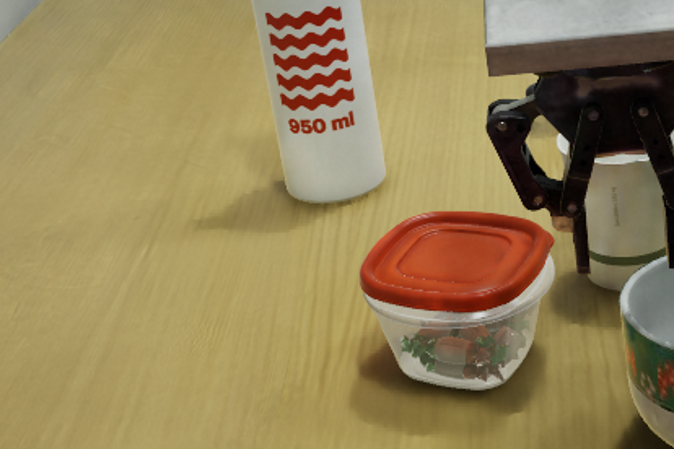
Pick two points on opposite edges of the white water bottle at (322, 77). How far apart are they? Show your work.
True size ≈ 9.0 cm
Endpoints: (267, 87), (371, 69)
Size in pixels = √((371 − 267)² + (87 − 69)²) = 106 px
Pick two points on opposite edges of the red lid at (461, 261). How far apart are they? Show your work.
True size ≈ 11.8 cm
Endpoints: (363, 261), (545, 261)
Size in pixels = 545 − 363 = 182 px
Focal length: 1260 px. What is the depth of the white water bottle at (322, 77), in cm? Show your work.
Distance = focal length × true size / size in pixels = 1260 × 9.0 / 106 = 107.0 cm
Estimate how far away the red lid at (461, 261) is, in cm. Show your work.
Distance = focal length × true size / size in pixels = 1260 × 11.8 / 182 = 81.7 cm
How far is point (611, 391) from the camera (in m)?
0.794
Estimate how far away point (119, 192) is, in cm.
119.7
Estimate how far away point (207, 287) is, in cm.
100.0
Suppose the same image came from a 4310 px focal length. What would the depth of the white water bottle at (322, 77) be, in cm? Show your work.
Distance = focal length × true size / size in pixels = 4310 × 9.0 / 106 = 365.9 cm
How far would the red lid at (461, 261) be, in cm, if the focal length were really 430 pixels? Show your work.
Distance = focal length × true size / size in pixels = 430 × 11.8 / 182 = 27.9 cm
